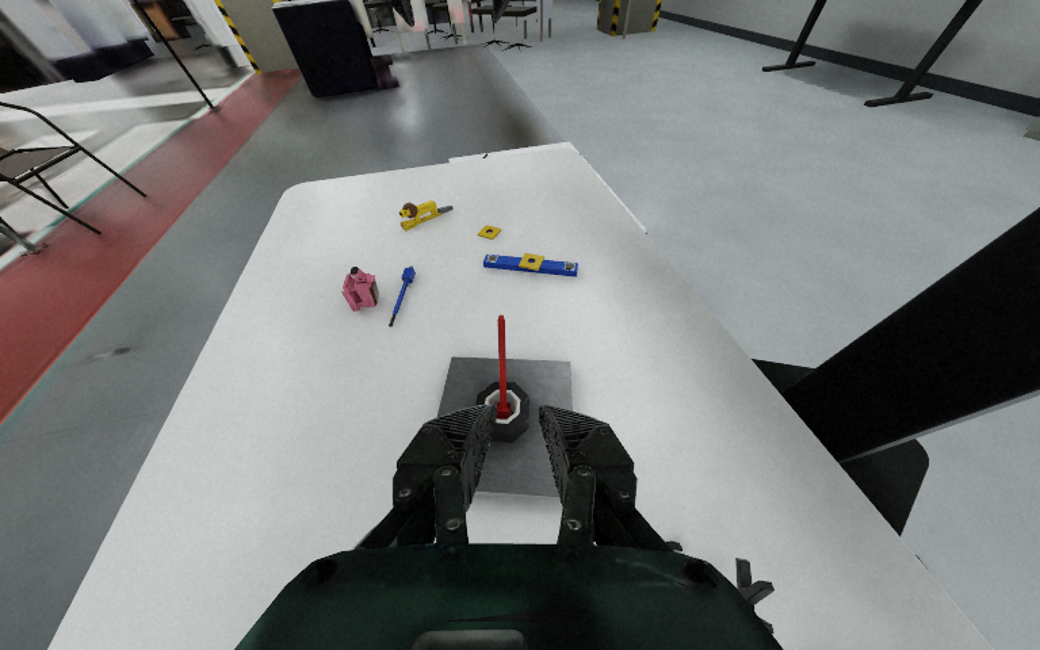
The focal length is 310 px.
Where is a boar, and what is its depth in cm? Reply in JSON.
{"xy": [360, 286], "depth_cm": 36.2}
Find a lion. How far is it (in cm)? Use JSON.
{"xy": [405, 225], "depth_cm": 49.2}
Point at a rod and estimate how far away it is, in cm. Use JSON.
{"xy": [503, 402], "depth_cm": 26.5}
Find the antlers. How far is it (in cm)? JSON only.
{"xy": [761, 587], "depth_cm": 12.9}
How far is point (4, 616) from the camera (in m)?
0.823
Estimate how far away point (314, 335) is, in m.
0.366
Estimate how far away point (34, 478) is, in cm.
104.7
